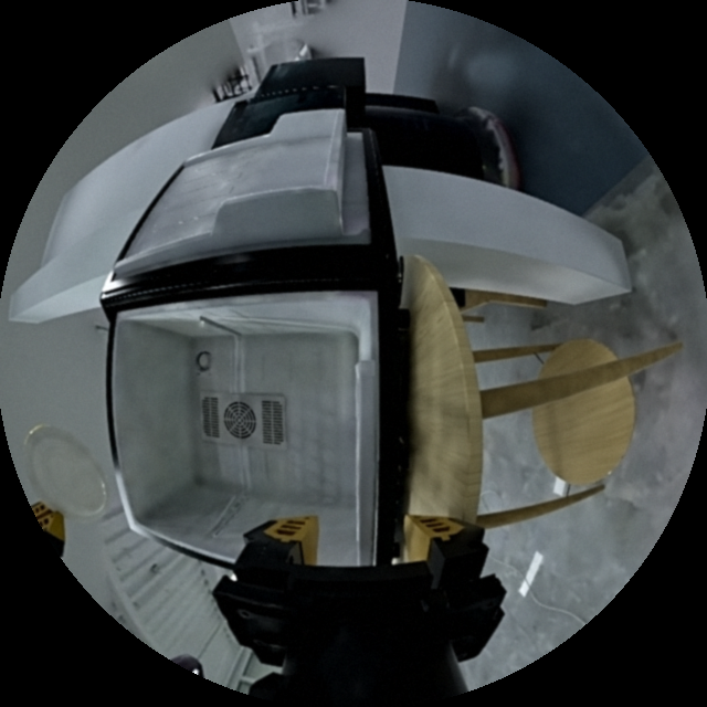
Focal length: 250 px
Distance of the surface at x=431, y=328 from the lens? It's 21.1 cm away.
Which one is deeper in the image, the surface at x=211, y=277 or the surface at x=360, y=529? The surface at x=211, y=277 is further.
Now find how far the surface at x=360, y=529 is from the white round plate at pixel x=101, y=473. Around 42.4 cm, point to point.
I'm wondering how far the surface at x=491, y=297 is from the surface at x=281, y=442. Looks like 80.1 cm.
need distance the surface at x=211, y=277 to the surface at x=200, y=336 29.3 cm
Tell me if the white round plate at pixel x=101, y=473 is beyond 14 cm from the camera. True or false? true
